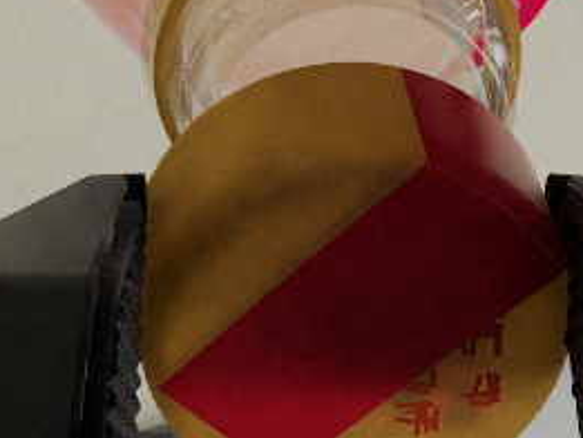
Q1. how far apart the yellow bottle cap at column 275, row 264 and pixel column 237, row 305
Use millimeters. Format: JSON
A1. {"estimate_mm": 4}

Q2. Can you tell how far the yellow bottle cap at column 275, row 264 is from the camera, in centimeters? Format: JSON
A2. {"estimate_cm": 10.0}

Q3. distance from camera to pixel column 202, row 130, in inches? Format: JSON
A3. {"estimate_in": 4.2}

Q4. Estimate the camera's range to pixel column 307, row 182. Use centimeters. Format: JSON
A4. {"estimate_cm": 9.7}

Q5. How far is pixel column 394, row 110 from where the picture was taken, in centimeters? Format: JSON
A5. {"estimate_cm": 10.2}

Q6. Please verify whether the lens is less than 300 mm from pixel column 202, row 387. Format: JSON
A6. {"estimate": true}

